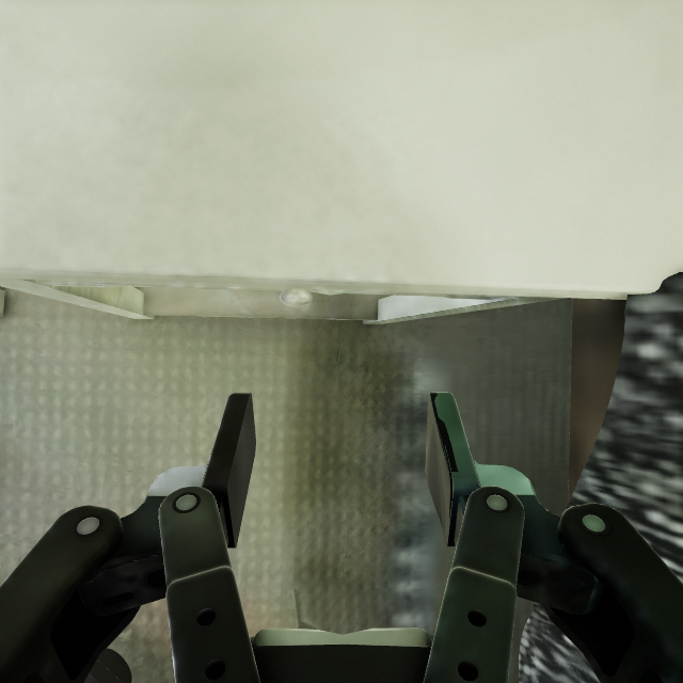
1. depth from camera for the spot at column 351, row 76
12.0 centimeters, roughly.
2. Figure out whether the spot at column 307, row 115 or the spot at column 6, row 544 is nearer the camera.
The spot at column 307, row 115 is closest.
3. Find the depth of the spot at column 17, row 544.
Somewhere near 72.7 centimeters.
4. From this vantage point, how far off is the spot at column 61, row 288?
36.1 centimeters, roughly.
5. distance camera the spot at column 243, row 430
Around 14.3 centimeters.
